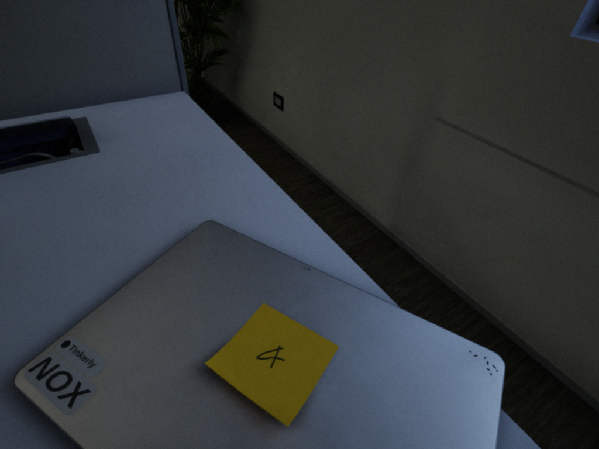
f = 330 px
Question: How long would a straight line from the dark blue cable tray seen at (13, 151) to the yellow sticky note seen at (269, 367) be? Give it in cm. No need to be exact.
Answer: 62

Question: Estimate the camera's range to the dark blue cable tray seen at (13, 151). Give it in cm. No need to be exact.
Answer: 58

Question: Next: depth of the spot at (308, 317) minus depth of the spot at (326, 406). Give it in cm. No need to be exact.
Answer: 5

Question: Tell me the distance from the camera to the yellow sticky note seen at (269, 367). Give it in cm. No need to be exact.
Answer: 26

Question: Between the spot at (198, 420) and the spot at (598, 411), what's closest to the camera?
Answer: spot at (198, 420)

